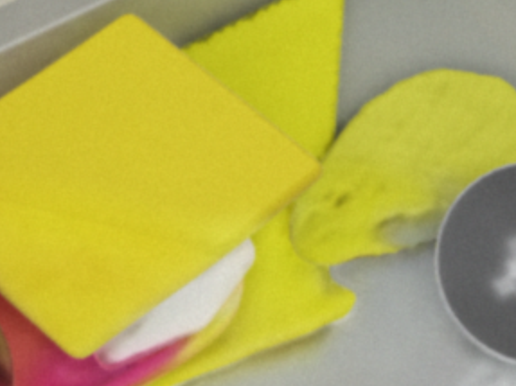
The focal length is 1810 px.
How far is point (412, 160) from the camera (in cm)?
79.8
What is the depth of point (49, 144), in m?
0.744
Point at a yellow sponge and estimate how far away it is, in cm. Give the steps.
Position in the image: (115, 171)
Endpoints: (30, 79), (185, 285)
Span in pixels = √((185 − 30)² + (285 − 79)²) = 258 px
Real span ≈ 10.9 cm
Distance = focal length × real span ÷ span in pixels = 1810 × 10.9 ÷ 258 = 76.5 cm
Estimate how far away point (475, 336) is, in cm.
74.9
